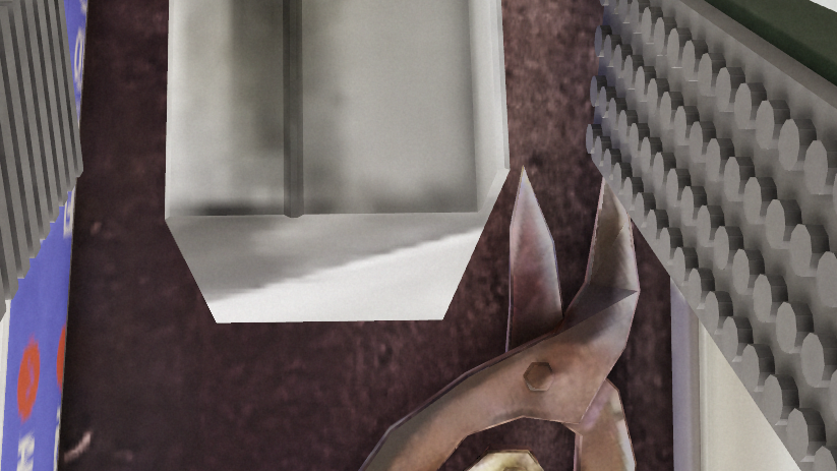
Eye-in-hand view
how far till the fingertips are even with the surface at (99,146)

17.1 cm.

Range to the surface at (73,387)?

30.8 cm.

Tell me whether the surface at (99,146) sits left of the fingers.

Yes.

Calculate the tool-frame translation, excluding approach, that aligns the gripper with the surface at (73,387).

6.9 cm to the left, 12.7 cm down.

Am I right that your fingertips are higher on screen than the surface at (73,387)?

Yes.

